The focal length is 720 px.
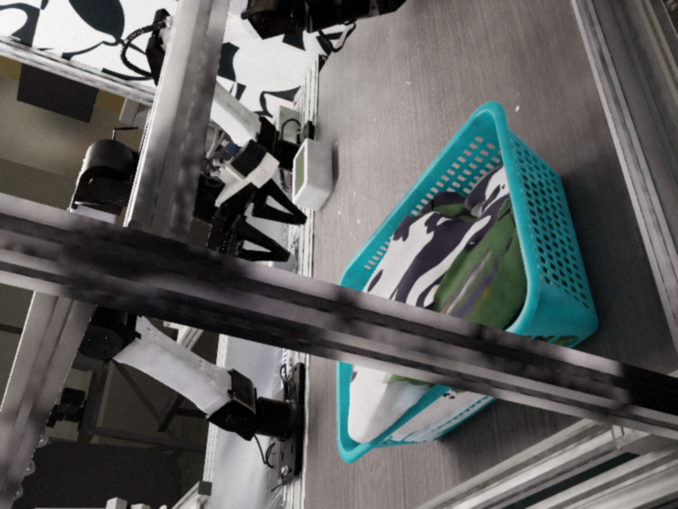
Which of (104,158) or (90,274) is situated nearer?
(90,274)

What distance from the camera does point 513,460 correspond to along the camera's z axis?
0.70 meters

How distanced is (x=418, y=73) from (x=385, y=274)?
473 mm

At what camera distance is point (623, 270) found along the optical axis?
2.063ft

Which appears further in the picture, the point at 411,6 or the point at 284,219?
the point at 411,6

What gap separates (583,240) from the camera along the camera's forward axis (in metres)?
0.69

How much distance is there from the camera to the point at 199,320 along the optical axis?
0.36 meters

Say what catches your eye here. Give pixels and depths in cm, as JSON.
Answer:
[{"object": "teal plastic basket", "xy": [573, 315], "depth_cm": 60.9}, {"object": "white digital timer", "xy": [315, 177], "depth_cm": 138.4}]

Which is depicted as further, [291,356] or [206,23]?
[291,356]

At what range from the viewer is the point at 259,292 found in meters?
0.37

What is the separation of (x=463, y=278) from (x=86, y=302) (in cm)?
38.9

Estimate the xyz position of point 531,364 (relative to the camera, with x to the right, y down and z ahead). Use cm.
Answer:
(11.6, 6.6, 43.6)

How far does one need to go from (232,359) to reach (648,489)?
123.8cm

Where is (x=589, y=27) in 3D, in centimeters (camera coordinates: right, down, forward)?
(27.8, -25.1, 80.1)

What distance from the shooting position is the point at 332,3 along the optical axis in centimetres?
117.7

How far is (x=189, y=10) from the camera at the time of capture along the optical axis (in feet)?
1.49

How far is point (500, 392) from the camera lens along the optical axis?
42.9cm

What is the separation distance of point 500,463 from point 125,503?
1.17 m
